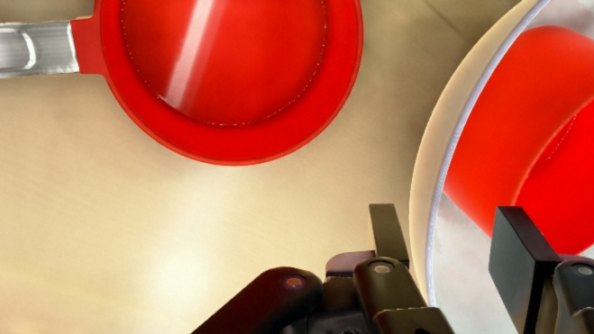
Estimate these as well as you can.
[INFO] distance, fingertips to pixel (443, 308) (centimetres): 6.5
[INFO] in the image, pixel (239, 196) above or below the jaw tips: above
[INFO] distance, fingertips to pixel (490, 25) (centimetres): 12.6
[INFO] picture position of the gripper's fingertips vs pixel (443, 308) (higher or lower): higher
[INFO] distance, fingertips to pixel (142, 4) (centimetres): 11.6
